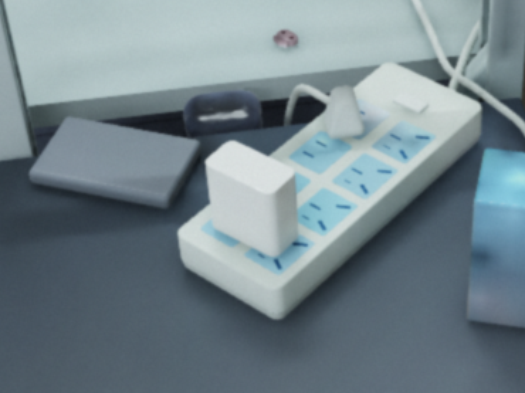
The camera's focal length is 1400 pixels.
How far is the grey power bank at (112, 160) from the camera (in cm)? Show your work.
Real span: about 10.8 cm
Opposite edges: (45, 148), (187, 175)
Span in pixels = sqrt((187 - 45)^2 + (175 - 148)^2) = 145 px
Depth = focal length * real span / span in pixels = 1400 * 10.8 / 145 = 104.3 cm
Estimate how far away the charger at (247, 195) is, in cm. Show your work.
Real span: about 6.5 cm
Opposite edges: (207, 175), (297, 220)
Span in pixels = sqrt((297 - 207)^2 + (220 - 175)^2) = 101 px
Depth = focal length * real span / span in pixels = 1400 * 6.5 / 101 = 90.1 cm
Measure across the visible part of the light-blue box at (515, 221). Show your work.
Real span: about 11.4 cm
Opposite edges: (502, 324), (524, 153)
Span in pixels = sqrt((524 - 502)^2 + (324 - 153)^2) = 172 px
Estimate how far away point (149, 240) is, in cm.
96.6
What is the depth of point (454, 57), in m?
1.113
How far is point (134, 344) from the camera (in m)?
0.899
